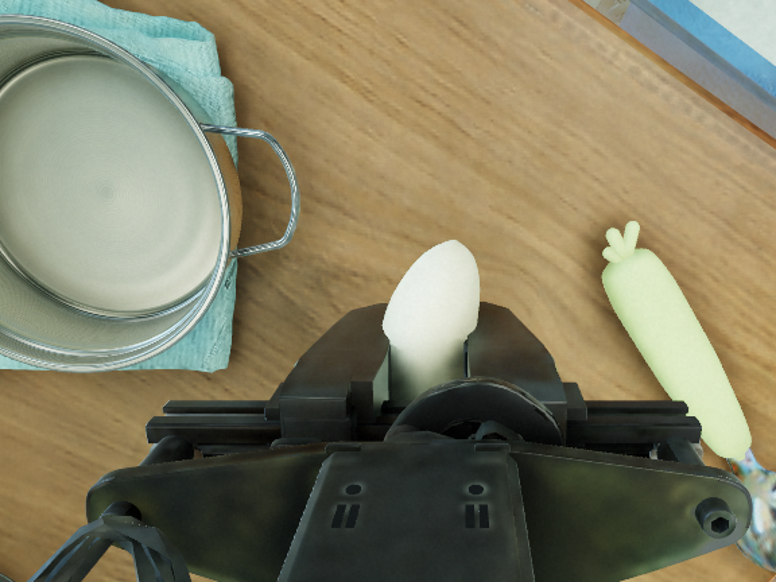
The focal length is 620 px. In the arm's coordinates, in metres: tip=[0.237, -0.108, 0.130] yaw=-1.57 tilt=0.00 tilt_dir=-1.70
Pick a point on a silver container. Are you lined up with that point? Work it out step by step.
Silver container: at (99, 140)
Spot straight below the gripper: (440, 277)
Gap right in the image ≈ -0.106 m
Gap up in the image ≈ 0.048 m
Image right, in the arm's axes = (cos(yaw), sin(yaw)) = (cos(-1.57), sin(-1.57)) = (0.001, -1.000)
Image up, in the arm's axes = (-sin(yaw), cos(yaw)) = (1.000, 0.001)
Move = gap right × image right + gap up × image up = -0.106 × (0.001, -1.000) + 0.048 × (1.000, 0.001) = (0.048, 0.106) m
New position = tip + move = (0.237, -0.108) + (0.048, 0.106) = (0.285, -0.002) m
Length of the move = √(0.048² + 0.106²) = 0.116 m
Lined up (within 0.02 m)? 0.116 ≥ 0.02, so no
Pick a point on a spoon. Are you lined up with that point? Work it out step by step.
Spoon: at (640, 298)
Spot straight below the gripper: (440, 277)
Gap right in the image ≈ 0.066 m
Gap up in the image ≈ -0.002 m
Image right, in the arm's axes = (cos(yaw), sin(yaw)) = (cos(-1.57), sin(-1.57)) = (0.001, -1.000)
Image up, in the arm's axes = (-sin(yaw), cos(yaw)) = (1.000, 0.001)
Move = gap right × image right + gap up × image up = 0.066 × (0.001, -1.000) + (-0.002) × (1.000, 0.001) = (-0.002, -0.066) m
New position = tip + move = (0.237, -0.108) + (-0.002, -0.066) = (0.235, -0.174) m
Length of the move = √((-0.002)² + (-0.066)²) = 0.066 m
Lined up (within 0.02 m)? 0.066 ≥ 0.02, so no
